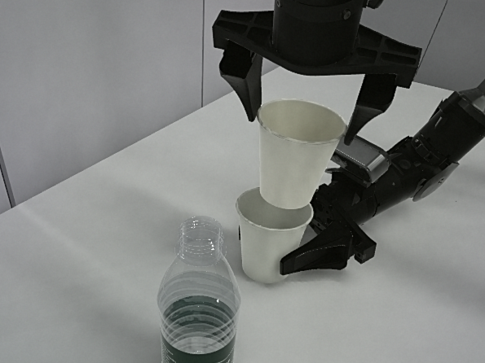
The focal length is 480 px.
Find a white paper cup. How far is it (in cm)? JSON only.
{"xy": [299, 146], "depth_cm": 38.6}
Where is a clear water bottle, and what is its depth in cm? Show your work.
Location: (205, 359)
Endpoints: (158, 311), (239, 311)
Size in the image = 239 - 158 = 81 px
True size: about 5.7 cm
Depth = focal length * true size / size in the image = 480 * 5.7 / 81 = 33.8 cm
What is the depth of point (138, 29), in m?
0.692
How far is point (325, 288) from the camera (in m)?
0.507
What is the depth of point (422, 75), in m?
1.018
